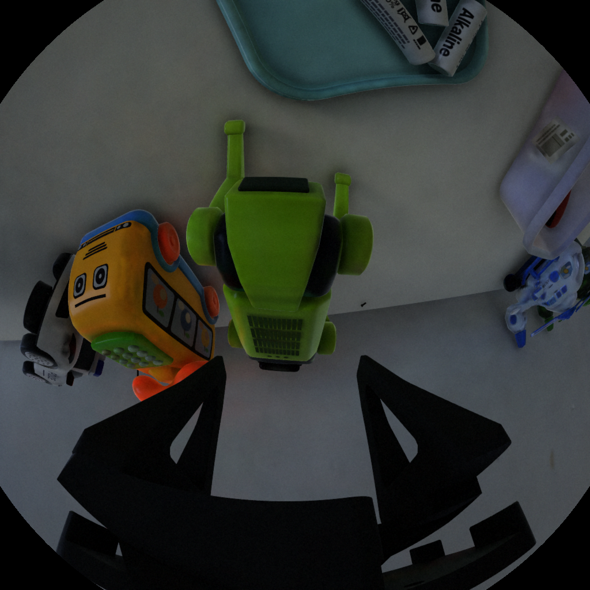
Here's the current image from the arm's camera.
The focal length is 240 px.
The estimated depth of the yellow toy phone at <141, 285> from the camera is 4.0 inches.
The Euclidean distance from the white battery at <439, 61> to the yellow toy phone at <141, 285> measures 7.0 inches.
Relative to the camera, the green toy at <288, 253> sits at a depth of 2.6 inches.
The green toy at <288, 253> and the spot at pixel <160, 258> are 3.5 inches apart.
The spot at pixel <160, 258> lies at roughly 4.6 inches from the camera.
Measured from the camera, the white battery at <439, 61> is 2.3 inches away.
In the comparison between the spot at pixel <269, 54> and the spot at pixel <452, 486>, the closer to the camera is the spot at pixel <452, 486>.
